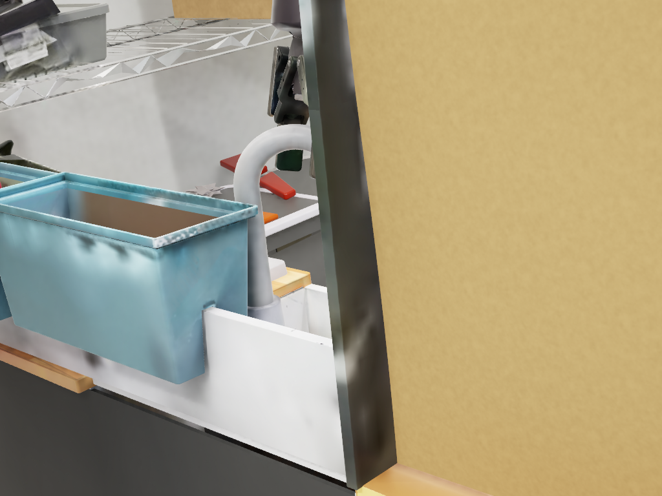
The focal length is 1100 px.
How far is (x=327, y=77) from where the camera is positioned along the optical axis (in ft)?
2.190

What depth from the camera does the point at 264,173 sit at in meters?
2.576

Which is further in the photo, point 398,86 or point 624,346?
point 398,86

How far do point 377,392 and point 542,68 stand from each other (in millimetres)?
265

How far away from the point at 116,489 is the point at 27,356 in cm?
15.3

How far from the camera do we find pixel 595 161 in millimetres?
584

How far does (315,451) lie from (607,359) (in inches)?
9.69

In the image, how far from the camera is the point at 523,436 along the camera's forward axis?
2.247ft

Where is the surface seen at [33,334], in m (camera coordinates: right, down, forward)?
(-0.277, 0.080, 1.024)

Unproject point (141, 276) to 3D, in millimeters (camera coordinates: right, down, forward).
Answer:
(-138, 21, 800)

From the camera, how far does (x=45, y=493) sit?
1.121 metres

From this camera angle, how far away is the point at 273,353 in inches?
30.65

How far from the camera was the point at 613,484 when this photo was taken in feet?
2.127

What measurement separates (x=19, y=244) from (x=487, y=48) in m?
0.472

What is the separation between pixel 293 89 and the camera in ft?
2.910

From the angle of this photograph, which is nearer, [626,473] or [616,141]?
[616,141]

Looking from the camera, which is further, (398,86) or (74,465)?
(74,465)
